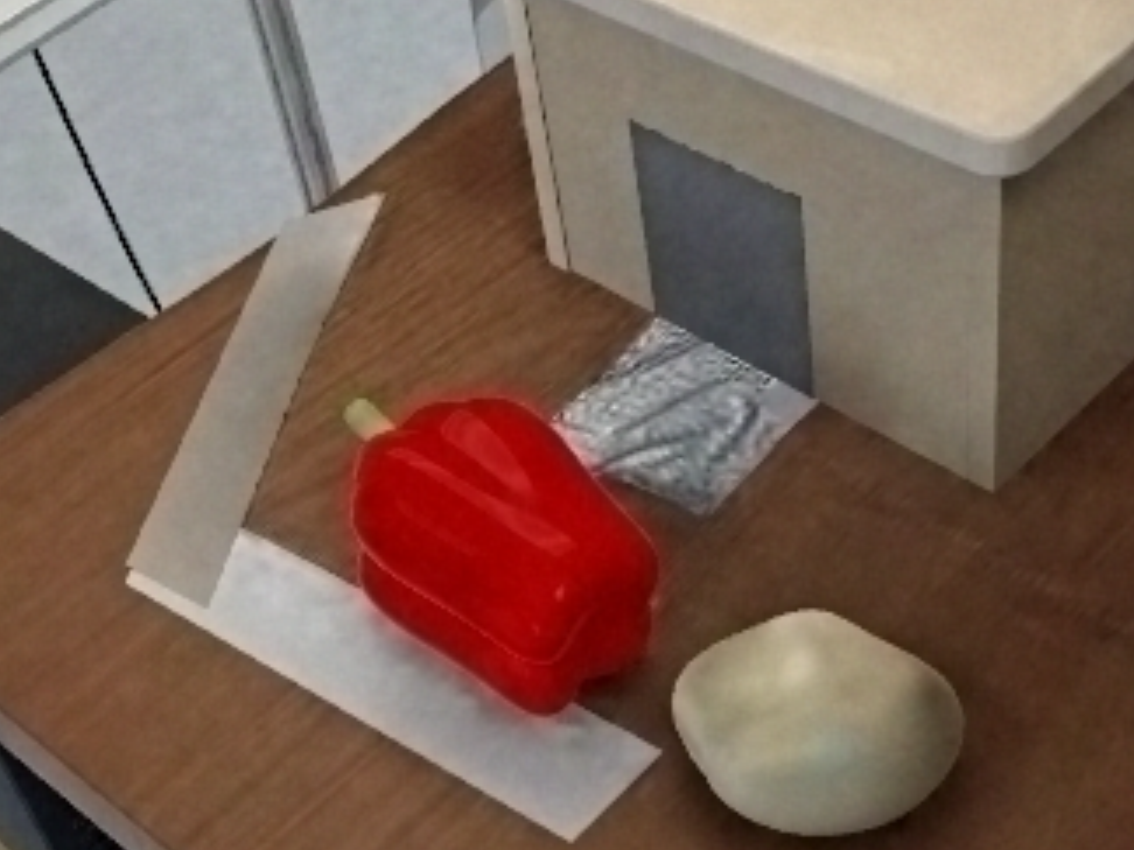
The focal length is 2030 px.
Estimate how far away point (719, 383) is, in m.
0.47
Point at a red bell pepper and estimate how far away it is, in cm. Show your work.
Position in the image: (467, 515)
Edge pixels: (390, 622), (577, 458)
Size in the image = √((577 - 390)² + (622 - 458)²) = 249 px
Physical size ≈ 5.1 cm
Distance from the camera = focal length × physical size / size in the image = 2030 × 5.1 / 249 = 41.6 cm
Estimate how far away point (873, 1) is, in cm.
38.8
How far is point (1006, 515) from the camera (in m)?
0.43
